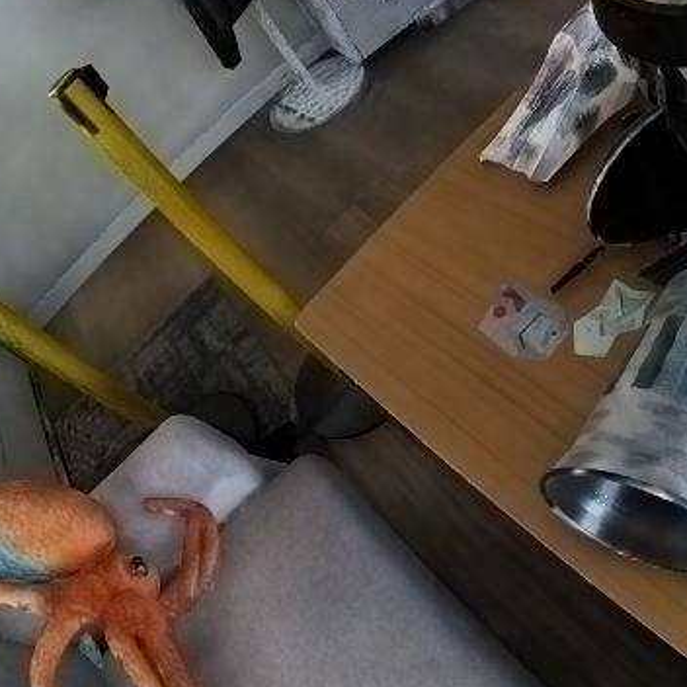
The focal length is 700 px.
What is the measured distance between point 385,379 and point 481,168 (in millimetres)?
174

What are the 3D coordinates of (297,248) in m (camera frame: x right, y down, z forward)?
(-0.138, -0.276, 2.068)

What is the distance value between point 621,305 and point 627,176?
0.263 feet

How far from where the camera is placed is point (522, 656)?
1169 mm

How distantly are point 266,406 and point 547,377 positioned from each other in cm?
145.9

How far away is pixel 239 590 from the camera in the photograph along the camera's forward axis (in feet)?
3.527

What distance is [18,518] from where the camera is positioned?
3.201 feet

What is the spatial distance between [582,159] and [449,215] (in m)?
0.101

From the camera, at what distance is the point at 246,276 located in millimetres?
1388

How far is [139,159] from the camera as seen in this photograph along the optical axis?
1160mm

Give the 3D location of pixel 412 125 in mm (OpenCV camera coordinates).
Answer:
(201, -672, 2101)

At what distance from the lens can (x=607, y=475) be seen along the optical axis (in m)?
0.239

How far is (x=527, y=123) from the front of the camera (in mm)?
468

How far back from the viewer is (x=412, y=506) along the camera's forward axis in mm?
1447
